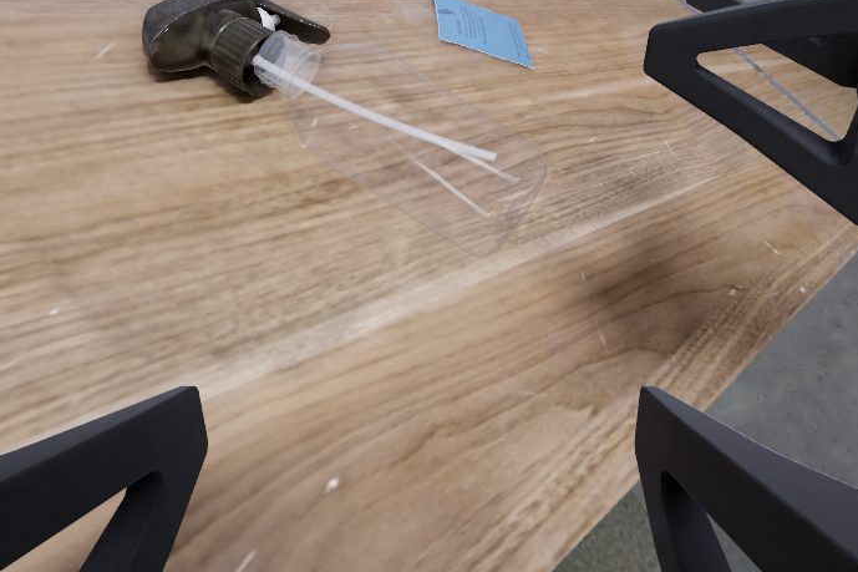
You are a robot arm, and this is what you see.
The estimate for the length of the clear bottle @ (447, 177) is 14.0 cm.
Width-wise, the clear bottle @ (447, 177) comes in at 5.8 cm.
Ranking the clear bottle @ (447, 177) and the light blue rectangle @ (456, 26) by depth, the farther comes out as the light blue rectangle.
